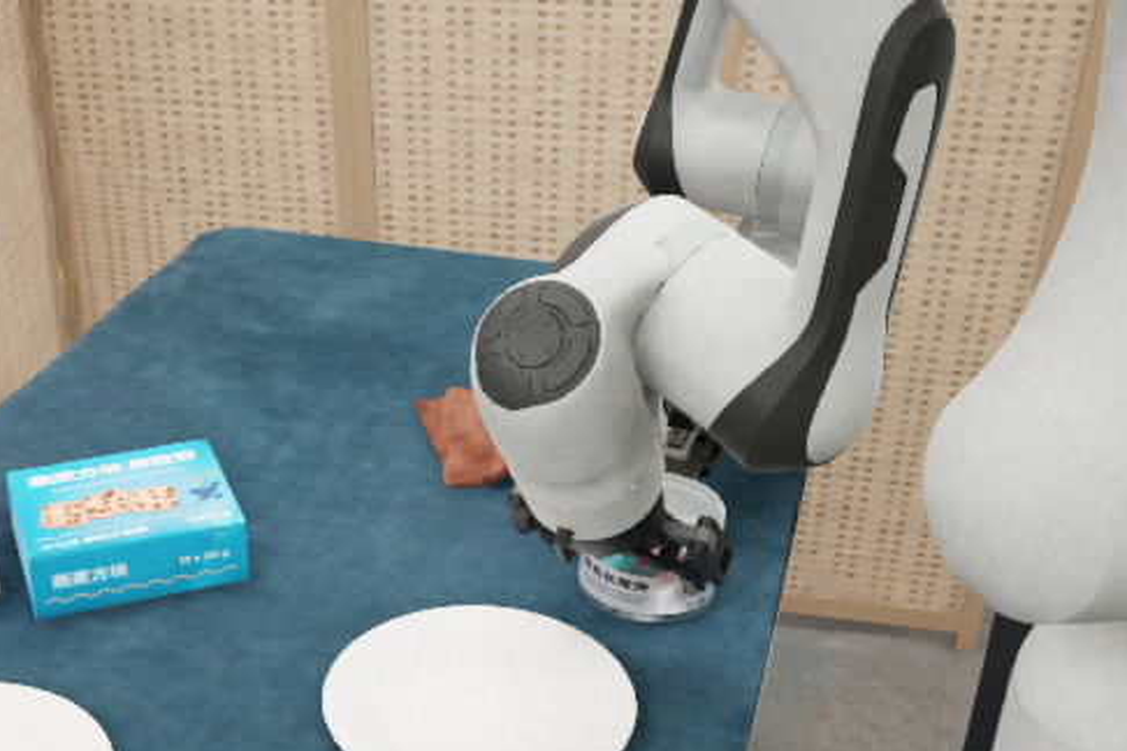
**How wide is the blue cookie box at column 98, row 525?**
0.162 metres

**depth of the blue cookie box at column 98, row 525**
1.148 metres

